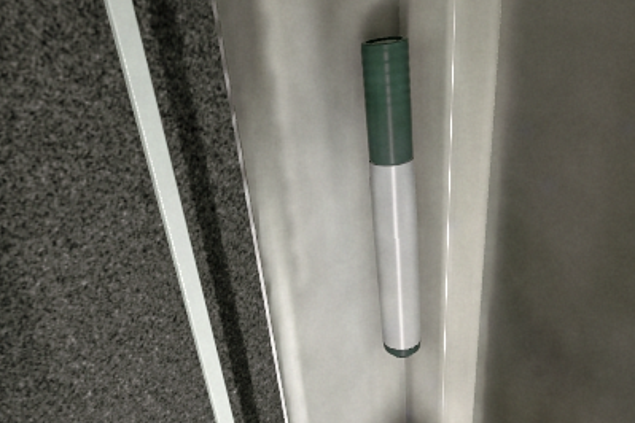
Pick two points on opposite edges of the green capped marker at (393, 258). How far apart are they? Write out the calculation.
Actual span ~ 1.8 cm
Edge pixels: (375, 259), (418, 257)
Span in pixels = sqrt((418 - 375)**2 + (259 - 257)**2) = 43 px
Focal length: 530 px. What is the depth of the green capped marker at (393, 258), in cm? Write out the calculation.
Distance from the camera = focal length * actual span / span in pixels = 530 * 1.8 / 43 = 22.2 cm
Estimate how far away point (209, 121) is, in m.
0.84
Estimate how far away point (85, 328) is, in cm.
86.3
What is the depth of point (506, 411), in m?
0.69
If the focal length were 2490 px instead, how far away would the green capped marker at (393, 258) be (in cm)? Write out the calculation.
Distance from the camera = focal length * actual span / span in pixels = 2490 * 1.8 / 43 = 104.2 cm
